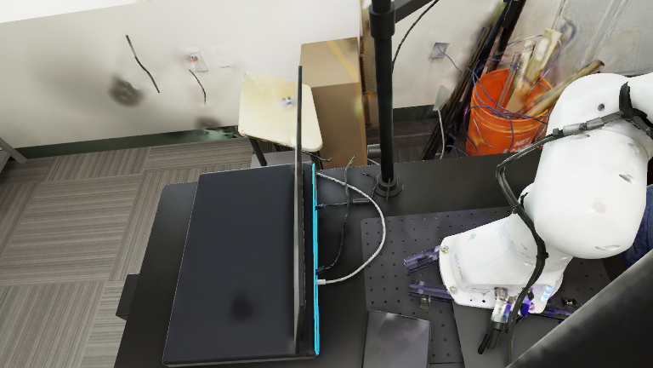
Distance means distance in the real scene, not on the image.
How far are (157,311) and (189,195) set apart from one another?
0.295m

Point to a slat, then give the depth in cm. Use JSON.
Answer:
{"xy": [542, 47], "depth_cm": 156.4}

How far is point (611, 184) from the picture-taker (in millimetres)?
411

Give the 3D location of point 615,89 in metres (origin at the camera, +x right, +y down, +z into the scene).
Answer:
(0.320, -0.104, 0.439)

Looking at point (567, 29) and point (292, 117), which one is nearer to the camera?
point (292, 117)

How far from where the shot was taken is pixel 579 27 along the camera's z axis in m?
1.450

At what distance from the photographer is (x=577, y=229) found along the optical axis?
1.364 feet

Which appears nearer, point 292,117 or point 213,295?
point 213,295

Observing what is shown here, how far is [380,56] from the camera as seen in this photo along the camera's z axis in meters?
0.624

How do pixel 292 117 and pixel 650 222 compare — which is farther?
pixel 292 117

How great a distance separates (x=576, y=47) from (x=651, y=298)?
176.6 cm

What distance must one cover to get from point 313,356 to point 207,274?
0.927 ft

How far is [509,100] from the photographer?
1.716 m

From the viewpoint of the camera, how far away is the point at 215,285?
32.46 inches

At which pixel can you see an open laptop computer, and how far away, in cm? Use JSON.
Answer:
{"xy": [268, 209], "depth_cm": 91.2}

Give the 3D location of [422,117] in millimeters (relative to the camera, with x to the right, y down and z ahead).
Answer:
(499, -348, 2067)

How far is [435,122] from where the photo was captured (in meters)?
2.053

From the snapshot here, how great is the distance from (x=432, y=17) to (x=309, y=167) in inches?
40.03

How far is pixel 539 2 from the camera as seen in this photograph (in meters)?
1.554
